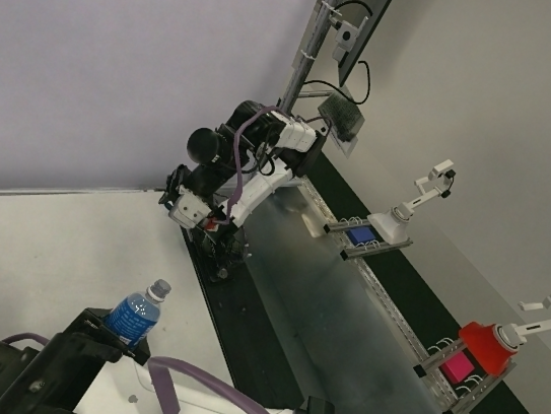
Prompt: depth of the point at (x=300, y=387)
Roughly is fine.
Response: 26 in

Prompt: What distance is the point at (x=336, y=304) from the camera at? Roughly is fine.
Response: 34 in

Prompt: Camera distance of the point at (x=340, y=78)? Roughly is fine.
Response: 30 in

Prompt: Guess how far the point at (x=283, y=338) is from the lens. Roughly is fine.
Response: 29 in

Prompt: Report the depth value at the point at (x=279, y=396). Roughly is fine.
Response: 25 in

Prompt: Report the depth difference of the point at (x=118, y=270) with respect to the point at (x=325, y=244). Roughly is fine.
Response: -14 in

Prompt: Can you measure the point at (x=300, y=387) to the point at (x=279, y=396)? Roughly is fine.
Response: 2 in

